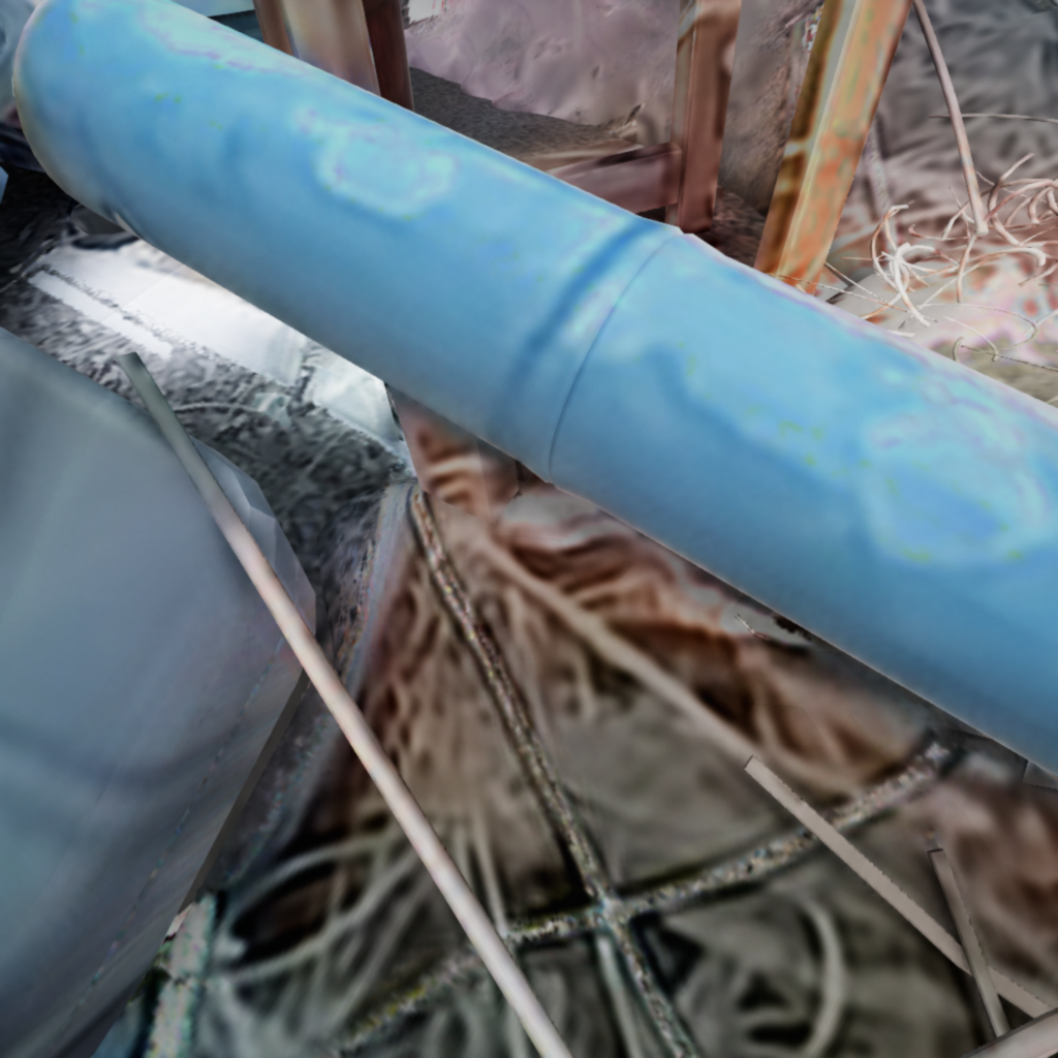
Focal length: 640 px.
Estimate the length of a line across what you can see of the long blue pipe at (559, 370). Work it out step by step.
True size ≈ 6.7 cm
Endpoints: (510, 455), (648, 219)
Size in the image = sqrt((648 - 510)^2 + (455 - 219)^2) = 273 px
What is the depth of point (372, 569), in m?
0.271
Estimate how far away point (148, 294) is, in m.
0.452
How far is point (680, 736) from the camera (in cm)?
20.8
